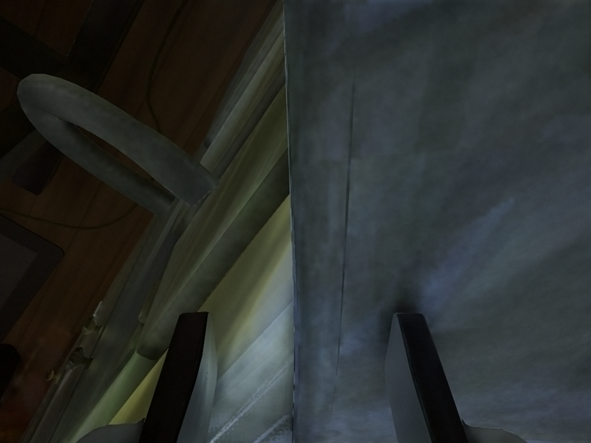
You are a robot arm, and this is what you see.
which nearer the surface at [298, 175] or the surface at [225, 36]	surface at [298, 175]
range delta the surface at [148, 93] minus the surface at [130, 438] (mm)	942
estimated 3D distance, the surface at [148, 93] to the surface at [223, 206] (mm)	856
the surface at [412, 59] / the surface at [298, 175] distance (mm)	26
